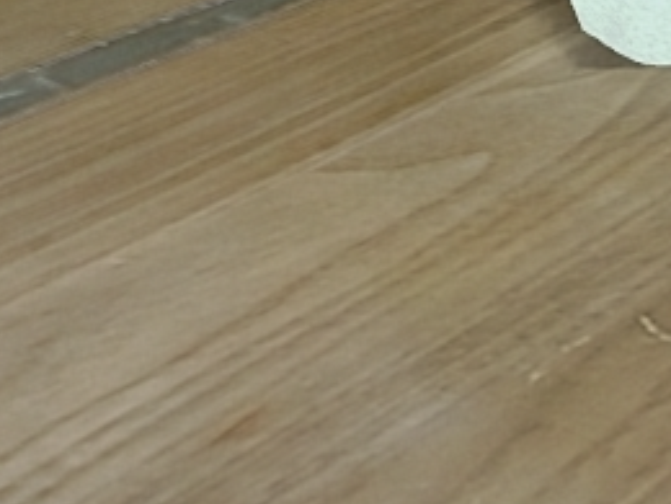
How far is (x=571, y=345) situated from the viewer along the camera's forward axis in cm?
30.0

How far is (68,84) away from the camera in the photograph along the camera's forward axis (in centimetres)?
39.6

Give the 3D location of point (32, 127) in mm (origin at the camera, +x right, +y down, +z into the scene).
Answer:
(-71, -29, 374)

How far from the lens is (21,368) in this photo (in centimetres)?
28.6

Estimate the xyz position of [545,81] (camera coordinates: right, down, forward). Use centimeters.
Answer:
(5.1, -4.1, 40.5)

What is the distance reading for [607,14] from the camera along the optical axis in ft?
1.373

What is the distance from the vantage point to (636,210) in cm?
34.7

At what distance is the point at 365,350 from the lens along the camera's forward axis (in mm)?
296

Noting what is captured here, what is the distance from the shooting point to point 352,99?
0.392 meters

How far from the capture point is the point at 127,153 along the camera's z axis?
36.3 cm

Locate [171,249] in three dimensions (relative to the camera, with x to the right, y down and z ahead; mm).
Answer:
(-33, -1, 326)

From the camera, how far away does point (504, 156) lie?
36.8 centimetres
